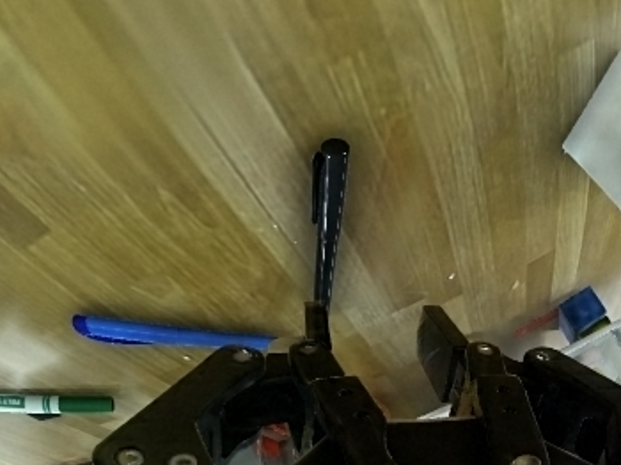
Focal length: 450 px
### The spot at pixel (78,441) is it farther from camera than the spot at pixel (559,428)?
Yes

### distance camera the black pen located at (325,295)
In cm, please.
25.2 centimetres

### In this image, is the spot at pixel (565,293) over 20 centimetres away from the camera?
Yes

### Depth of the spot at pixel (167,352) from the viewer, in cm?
28.2 centimetres

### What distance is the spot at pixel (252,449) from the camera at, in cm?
37.9 centimetres

